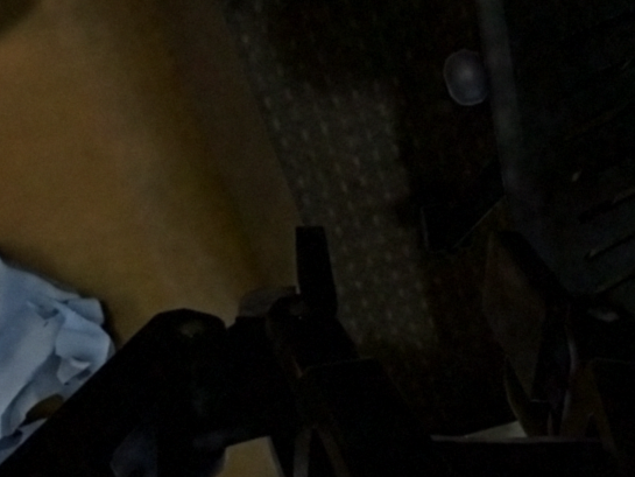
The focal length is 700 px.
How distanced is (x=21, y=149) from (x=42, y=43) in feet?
0.22

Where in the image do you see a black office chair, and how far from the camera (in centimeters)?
[551, 68], 37.4 centimeters

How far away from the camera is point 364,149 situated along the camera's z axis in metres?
0.87

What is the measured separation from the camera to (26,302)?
0.41 m

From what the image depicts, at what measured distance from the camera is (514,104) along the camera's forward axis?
37.2 centimetres

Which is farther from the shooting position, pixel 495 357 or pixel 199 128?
pixel 495 357

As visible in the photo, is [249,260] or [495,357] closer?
[249,260]

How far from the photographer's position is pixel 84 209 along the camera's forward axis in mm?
429

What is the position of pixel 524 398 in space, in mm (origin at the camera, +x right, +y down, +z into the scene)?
(110, 84, 389)

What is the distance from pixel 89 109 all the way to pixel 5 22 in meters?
0.07

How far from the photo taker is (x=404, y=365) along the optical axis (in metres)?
0.99

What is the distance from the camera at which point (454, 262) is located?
934 millimetres

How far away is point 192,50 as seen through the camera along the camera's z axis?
19.72 inches

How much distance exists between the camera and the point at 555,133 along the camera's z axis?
1.271ft

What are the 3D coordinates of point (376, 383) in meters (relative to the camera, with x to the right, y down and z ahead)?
(0.008, 0.019, 0.099)

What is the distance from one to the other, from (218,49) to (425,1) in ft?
1.02

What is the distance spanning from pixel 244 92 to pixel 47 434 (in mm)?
599
